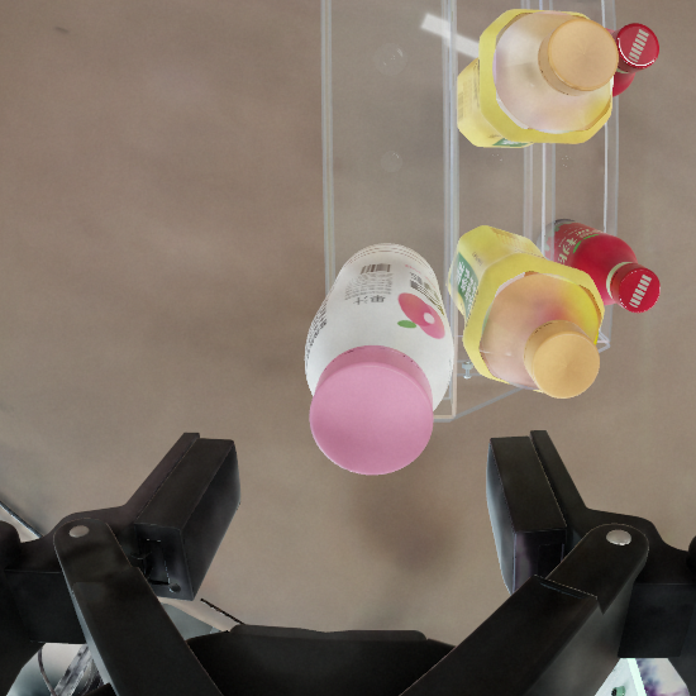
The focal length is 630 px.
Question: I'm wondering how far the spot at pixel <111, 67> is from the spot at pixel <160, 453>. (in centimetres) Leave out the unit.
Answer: 37.3

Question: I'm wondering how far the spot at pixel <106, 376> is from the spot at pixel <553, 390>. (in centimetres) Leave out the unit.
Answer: 47.2

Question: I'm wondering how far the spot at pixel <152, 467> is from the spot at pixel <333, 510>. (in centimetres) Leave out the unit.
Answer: 18.7

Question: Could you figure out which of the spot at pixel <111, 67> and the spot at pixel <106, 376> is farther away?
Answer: spot at pixel <106, 376>

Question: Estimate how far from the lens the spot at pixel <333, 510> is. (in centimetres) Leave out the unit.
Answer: 60.7

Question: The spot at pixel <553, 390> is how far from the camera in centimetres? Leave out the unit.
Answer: 23.9

